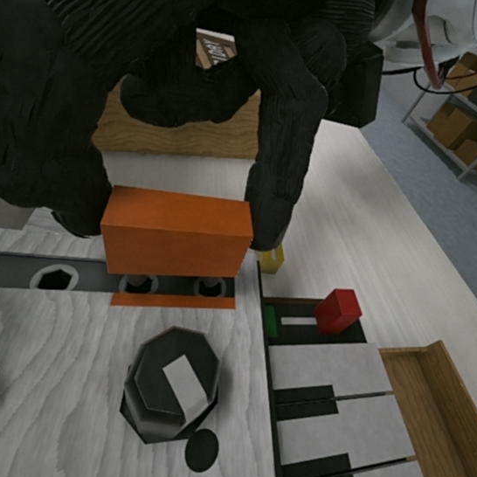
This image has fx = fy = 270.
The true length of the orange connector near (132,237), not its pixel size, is 4.2cm.
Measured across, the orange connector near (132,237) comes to 2.9cm.
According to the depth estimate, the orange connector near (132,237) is 7.7cm from the camera.
